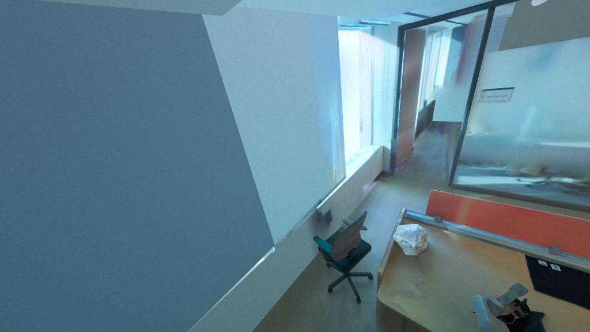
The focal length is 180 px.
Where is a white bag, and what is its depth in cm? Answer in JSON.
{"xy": [409, 240], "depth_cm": 155.6}
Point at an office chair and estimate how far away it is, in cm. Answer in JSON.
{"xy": [348, 246], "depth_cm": 174.4}
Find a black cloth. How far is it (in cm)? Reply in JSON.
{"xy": [567, 282], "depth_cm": 121.1}
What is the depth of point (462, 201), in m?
1.55
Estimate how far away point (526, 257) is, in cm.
138.1
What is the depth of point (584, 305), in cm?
109.7
